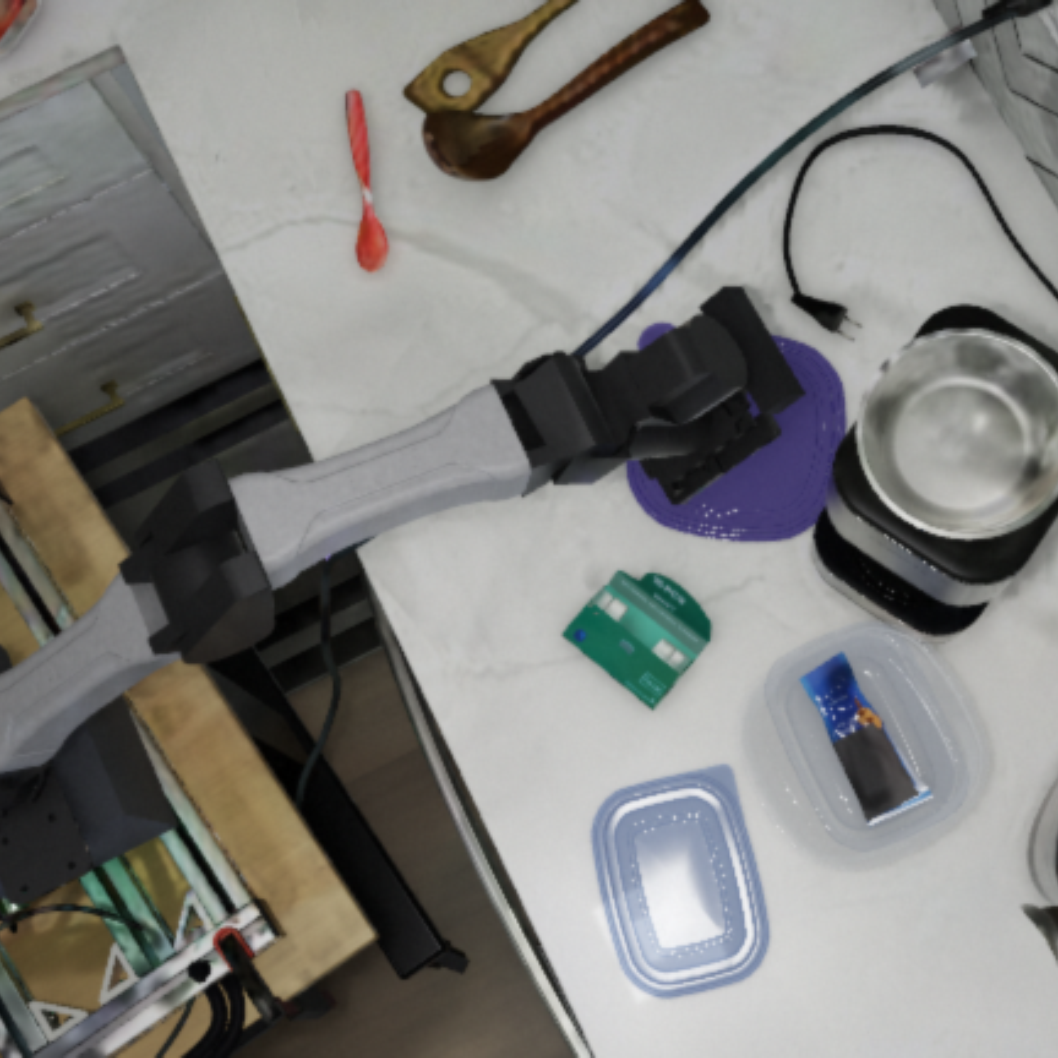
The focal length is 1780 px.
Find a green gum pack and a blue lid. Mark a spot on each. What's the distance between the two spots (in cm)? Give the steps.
Green gum pack: at (625, 635), depth: about 137.6 cm
Blue lid: at (682, 900), depth: about 134.0 cm
Offset in the image plane: about 20.2 cm
Depth offset = 137.6 - 134.0 = 3.6 cm
Distance = sqrt(offset in the image plane^2 + depth offset^2) = sqrt(20.2^2 + 3.6^2) = 20.5 cm
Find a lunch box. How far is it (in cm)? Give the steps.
Pixel: (877, 652)
Edges: (818, 639), (915, 834)
Apparent size = sqrt((915 - 818)^2 + (834 - 639)^2) = 218 px
True size: about 15.7 cm
Distance from the camera = focal length * true size / apparent size = 1780 * 15.7 / 218 = 128.2 cm
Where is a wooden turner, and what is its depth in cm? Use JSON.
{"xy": [510, 42], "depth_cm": 150.2}
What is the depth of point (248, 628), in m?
1.132
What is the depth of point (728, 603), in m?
1.391
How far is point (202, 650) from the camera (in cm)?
113.2
